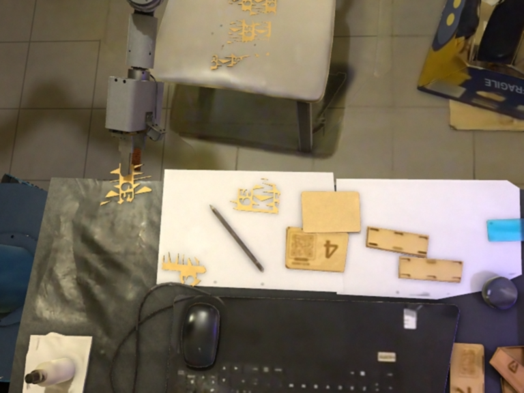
Operator: What length does the tan wooden side strip near (392, 239) have?
Options: 2.3 centimeters | 9.9 centimeters | 4.8 centimeters | 20.4 centimeters
Robot: 9.9 centimeters
Operator: Ignore everything else; how wide is the plain tan wooden panel near (343, 214)?
Options: 9.6 centimeters | 17.7 centimeters | 32.6 centimeters | 5.2 centimeters
Robot: 9.6 centimeters
Operator: What's the camera depth reading for the tan wooden side strip near (392, 239)?
Options: 85.2 centimeters | 163.6 centimeters
Robot: 85.2 centimeters
Operator: More than 2 centimeters wide: is that true of the tan wooden side strip near (392, 239)?
Options: No | Yes
Robot: Yes
